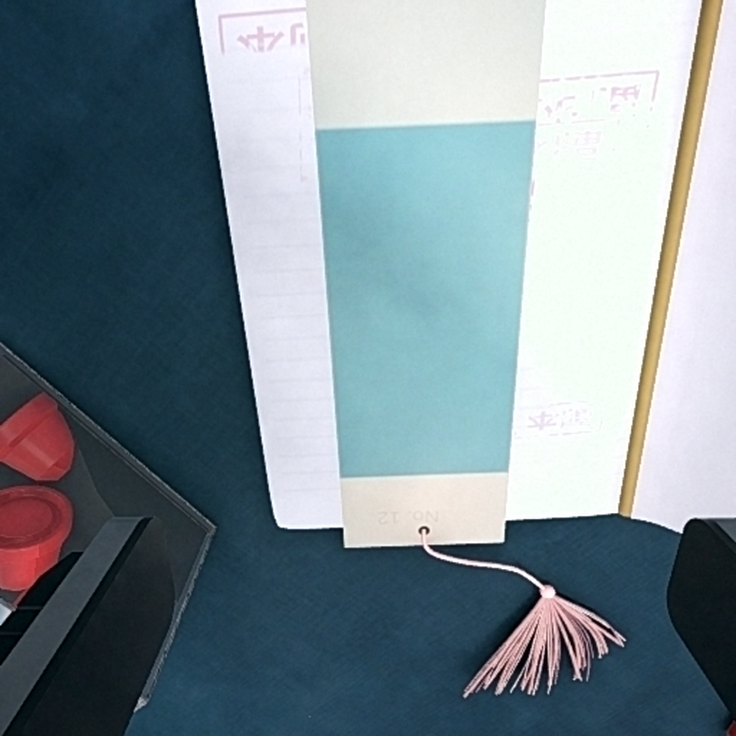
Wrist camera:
Depth reading at the bookmark located at (390,177)?
A. 11.1 centimeters B. 7.6 centimeters C. 5.2 centimeters D. 16.1 centimeters

D

which is deeper pixel (239,707) or pixel (705,163)
A. pixel (239,707) B. pixel (705,163)

A

What depth would a depth sensor at the camera report for pixel (283,539)?
A. 6.0 centimeters B. 11.5 centimeters C. 22.3 centimeters D. 3.1 centimeters

C

Depth-wise, which is further back, pixel (644,282) or pixel (226,605)?
A. pixel (644,282) B. pixel (226,605)

B

Is pixel (258,604) in front of pixel (167,40), as seen from the camera?
A. No B. Yes

A

How much distance lies between the bookmark located at (390,177) and pixel (226,605), point to point?
A. 19.7 centimeters B. 29.6 centimeters

A

Please give distance of pixel (644,282) from pixel (258,604).
A. 34.1 centimeters B. 12.5 centimeters C. 20.7 centimeters

C

